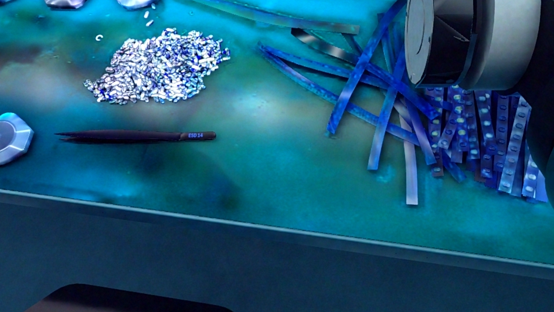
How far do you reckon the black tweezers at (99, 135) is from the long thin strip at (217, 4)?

17.8 cm.

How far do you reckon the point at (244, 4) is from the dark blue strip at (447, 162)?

25.2 cm.

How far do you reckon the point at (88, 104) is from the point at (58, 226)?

88.4 cm.

